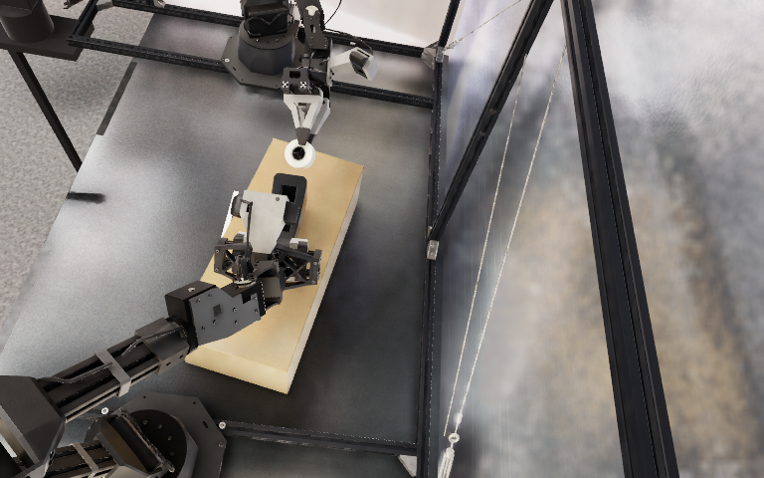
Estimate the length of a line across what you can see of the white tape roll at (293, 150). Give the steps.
Actual span ~ 5.4 cm
Edges: (284, 151), (315, 157)
Apparent span = sqrt((315 - 284)**2 + (157 - 151)**2) = 32 px
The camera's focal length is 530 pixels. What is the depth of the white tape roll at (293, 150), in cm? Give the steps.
Depth = focal length * actual span / apparent span = 530 * 5.4 / 32 = 89.4 cm
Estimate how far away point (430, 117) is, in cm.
129.2
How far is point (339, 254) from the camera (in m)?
1.061
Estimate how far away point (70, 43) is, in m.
1.235
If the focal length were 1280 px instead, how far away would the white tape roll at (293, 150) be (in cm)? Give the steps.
Depth = focal length * actual span / apparent span = 1280 * 5.4 / 32 = 216.0 cm
